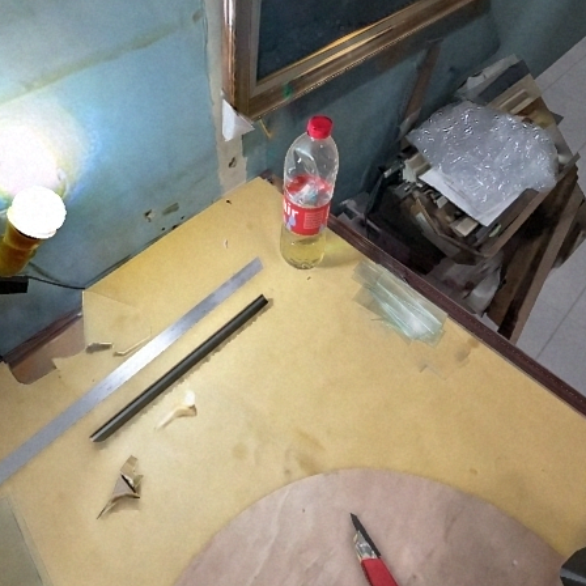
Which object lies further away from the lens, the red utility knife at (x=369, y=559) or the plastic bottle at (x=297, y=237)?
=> The plastic bottle.
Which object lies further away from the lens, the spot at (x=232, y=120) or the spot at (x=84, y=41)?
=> The spot at (x=232, y=120).
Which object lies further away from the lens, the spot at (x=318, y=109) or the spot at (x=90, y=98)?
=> The spot at (x=318, y=109).
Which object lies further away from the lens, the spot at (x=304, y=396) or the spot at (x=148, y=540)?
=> The spot at (x=304, y=396).
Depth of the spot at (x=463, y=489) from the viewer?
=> Around 58 centimetres.
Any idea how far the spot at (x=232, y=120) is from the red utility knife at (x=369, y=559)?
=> Around 67 centimetres.
